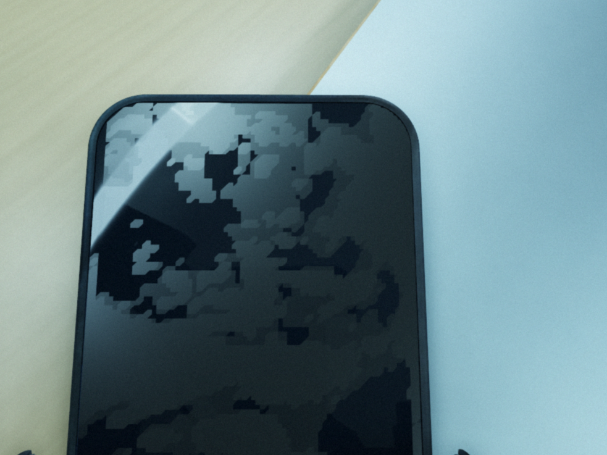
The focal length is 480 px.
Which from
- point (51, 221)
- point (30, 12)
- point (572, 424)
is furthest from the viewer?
point (30, 12)

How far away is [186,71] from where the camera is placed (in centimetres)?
16.8

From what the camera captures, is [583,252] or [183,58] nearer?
[583,252]

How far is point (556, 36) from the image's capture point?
0.550 ft

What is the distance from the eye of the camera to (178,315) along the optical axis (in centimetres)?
10.9

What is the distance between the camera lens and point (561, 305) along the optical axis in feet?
0.438

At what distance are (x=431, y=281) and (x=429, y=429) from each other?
4.0cm

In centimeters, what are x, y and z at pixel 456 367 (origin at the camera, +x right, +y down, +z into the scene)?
(4.0, 3.6, 12.4)

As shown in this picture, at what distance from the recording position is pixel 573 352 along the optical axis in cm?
12.9

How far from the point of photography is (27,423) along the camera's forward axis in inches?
4.94

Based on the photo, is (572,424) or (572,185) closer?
(572,424)

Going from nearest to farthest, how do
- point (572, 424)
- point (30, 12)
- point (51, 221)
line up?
1. point (572, 424)
2. point (51, 221)
3. point (30, 12)

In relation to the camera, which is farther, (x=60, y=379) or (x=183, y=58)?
(x=183, y=58)

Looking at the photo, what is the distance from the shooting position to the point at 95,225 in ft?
0.367

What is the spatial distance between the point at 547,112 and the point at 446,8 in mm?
50

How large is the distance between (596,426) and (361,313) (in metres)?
0.071

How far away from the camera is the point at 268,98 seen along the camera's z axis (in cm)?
11.7

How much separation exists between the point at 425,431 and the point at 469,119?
0.312ft

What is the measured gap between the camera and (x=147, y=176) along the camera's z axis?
4.48 inches

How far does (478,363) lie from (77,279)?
115 millimetres

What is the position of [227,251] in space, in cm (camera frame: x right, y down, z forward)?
(-1.8, 0.6, 11.1)

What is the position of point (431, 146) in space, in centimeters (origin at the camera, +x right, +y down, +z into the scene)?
(3.9, -2.5, 14.6)

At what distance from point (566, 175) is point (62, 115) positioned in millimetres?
163
